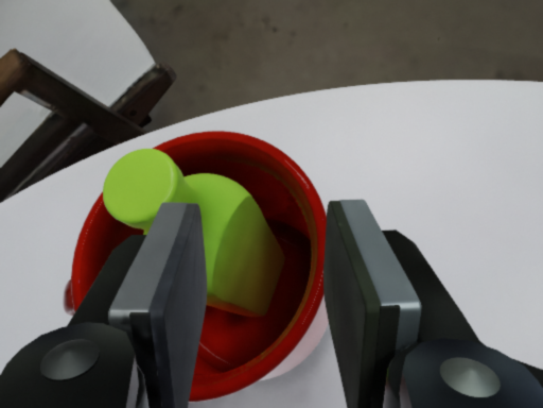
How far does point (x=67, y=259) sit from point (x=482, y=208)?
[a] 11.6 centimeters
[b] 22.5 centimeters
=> [b]
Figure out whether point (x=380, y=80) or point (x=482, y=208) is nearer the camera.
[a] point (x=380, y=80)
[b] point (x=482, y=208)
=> [b]
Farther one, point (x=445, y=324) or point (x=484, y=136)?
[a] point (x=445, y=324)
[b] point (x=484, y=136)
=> [b]
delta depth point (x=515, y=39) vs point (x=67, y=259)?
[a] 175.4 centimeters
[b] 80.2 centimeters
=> [b]
